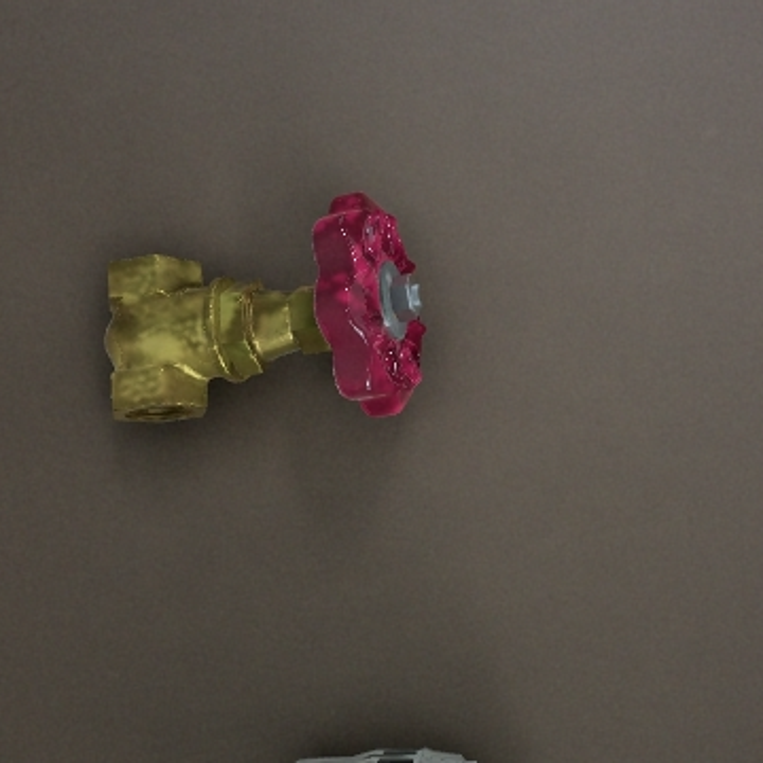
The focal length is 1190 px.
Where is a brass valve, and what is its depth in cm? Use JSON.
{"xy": [376, 359], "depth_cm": 26.2}
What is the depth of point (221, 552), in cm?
29.9
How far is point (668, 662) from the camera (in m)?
0.297
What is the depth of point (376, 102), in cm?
32.0
